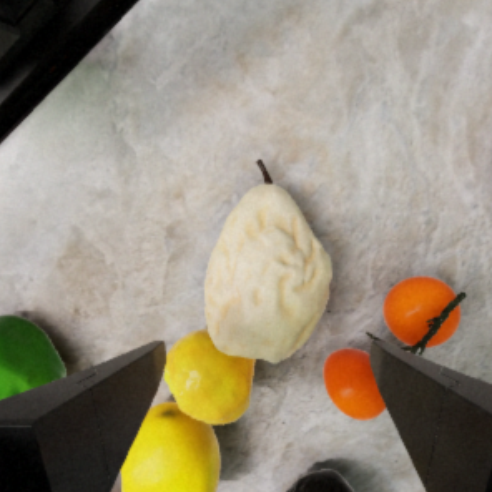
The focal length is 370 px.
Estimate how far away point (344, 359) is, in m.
0.22
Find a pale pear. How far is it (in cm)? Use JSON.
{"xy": [271, 243], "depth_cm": 17.3}
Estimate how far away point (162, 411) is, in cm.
23.4
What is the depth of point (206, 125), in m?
0.20
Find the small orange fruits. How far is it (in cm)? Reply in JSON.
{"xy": [426, 309], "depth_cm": 20.5}
